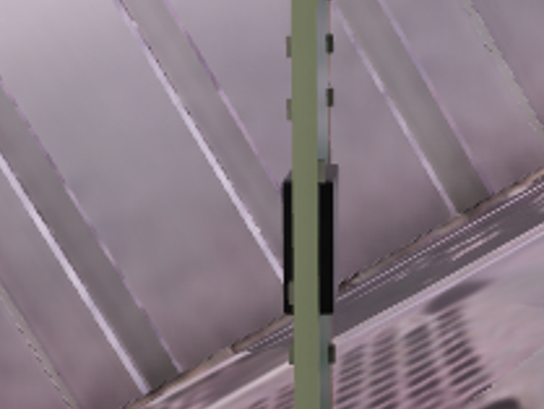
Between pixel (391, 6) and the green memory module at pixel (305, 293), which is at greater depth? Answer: pixel (391, 6)
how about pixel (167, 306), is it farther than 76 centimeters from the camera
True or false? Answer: false
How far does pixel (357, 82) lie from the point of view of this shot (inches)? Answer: 12.5 inches
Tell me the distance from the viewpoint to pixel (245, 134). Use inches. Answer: 12.7 inches
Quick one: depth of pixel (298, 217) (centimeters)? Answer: 9.4 centimeters
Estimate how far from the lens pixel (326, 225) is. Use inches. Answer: 3.8 inches
